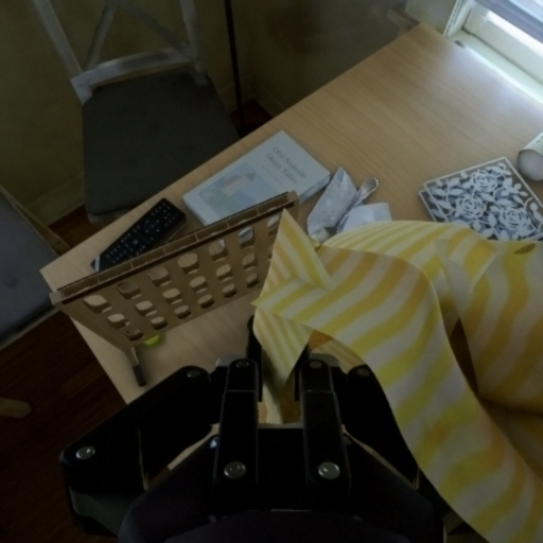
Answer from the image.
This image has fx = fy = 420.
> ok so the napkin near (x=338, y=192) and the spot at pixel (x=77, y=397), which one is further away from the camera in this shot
The spot at pixel (x=77, y=397).
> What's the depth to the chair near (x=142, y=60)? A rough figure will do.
About 1.16m.
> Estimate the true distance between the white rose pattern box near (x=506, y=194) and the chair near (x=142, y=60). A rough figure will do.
About 0.98m.
